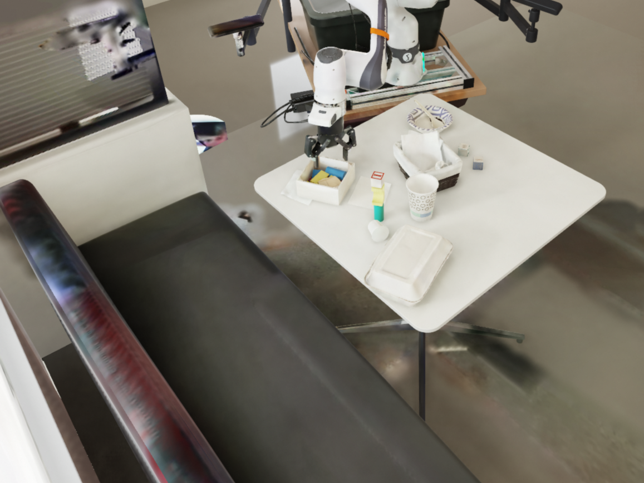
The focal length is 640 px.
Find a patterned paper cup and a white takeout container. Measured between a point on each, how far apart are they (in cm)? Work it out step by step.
Patterned paper cup: pixel (419, 208), depth ≈ 175.5 cm
White takeout container: pixel (390, 272), depth ≈ 155.1 cm
Difference across the image ≈ 16.9 cm
Depth difference = 175.5 - 155.1 = 20.4 cm
Straight-line distance = √(difference across the image² + depth difference²) = √(16.9² + 20.4²) = 26.5 cm
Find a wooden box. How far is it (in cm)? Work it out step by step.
Pixel: (320, 194)
Edge pixels: (301, 173), (350, 185)
Size in the image = √((350 - 301)² + (185 - 173)²) = 50 px
True size ≈ 15.2 cm
Depth = focal length × true size / size in the image = 640 × 15.2 / 50 = 194.6 cm
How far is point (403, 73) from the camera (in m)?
2.282
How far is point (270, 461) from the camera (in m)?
1.542
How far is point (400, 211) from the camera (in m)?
1.832
